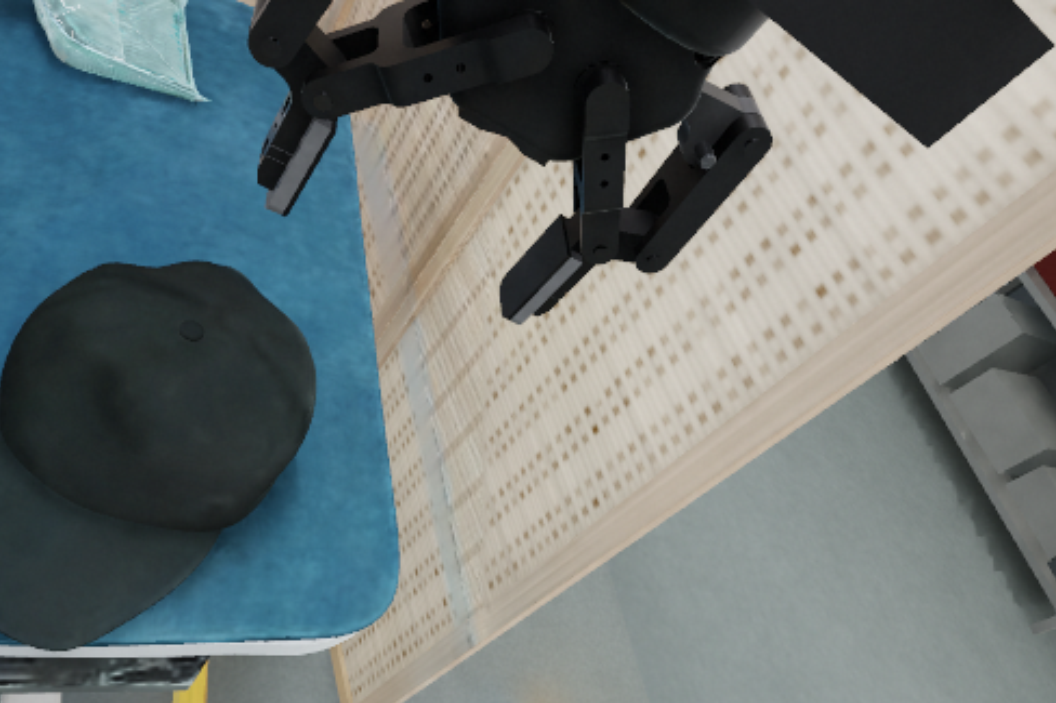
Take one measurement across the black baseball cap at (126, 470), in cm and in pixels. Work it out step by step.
Real size ≈ 15.9 cm
Edge pixels: (4, 367), (213, 544)
Size in pixels = √((213 − 4)² + (544 − 367)²) = 274 px
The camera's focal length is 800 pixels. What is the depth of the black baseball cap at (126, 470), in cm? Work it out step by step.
Depth = focal length × real size ÷ size in pixels = 800 × 15.9 ÷ 274 = 46.4 cm
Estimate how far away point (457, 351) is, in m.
0.994
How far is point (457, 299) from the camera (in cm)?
99.7
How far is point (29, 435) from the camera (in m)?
0.429
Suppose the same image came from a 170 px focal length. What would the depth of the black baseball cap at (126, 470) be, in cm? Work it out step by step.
Depth = focal length × real size ÷ size in pixels = 170 × 15.9 ÷ 274 = 9.9 cm
